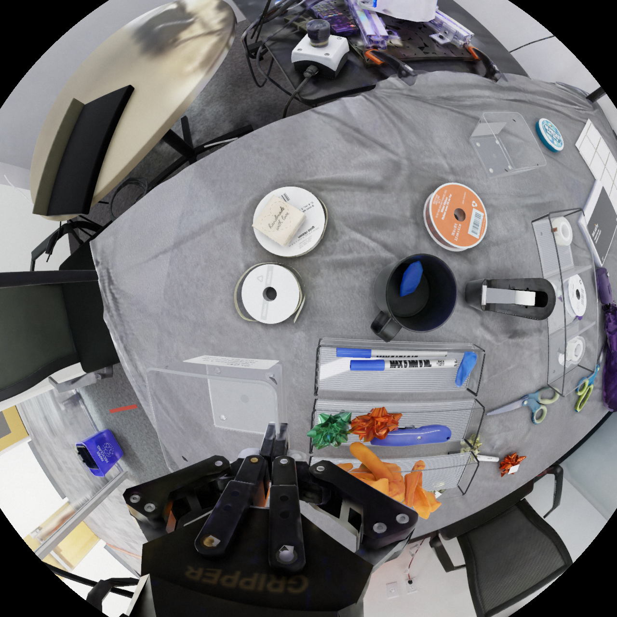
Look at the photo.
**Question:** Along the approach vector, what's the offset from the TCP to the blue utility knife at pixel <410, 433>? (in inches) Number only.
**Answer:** 5.7

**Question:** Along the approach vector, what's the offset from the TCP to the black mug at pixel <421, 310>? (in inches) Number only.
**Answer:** 6.4

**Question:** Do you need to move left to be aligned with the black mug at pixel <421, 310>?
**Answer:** No

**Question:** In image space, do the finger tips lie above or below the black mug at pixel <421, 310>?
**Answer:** Below

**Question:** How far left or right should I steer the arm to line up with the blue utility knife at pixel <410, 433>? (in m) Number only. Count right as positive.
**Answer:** 0.166

